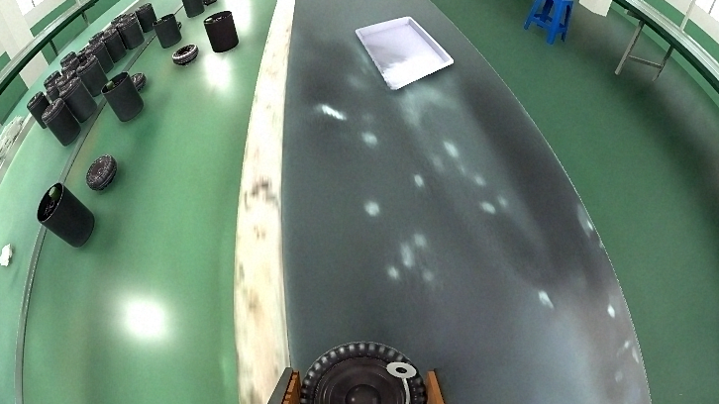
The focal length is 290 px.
The white rail at (x=250, y=296) — how far ahead of the fingertips along the approach axis?
10.5 centimeters
The black cylindrical container at (x=66, y=226) — how far ahead of the fingertips along the approach axis?
11.5 centimeters
How much do I need to move up or down, in my own frame, to center the gripper on the black cylindrical container at (x=66, y=226)?
up by 3.7 centimeters
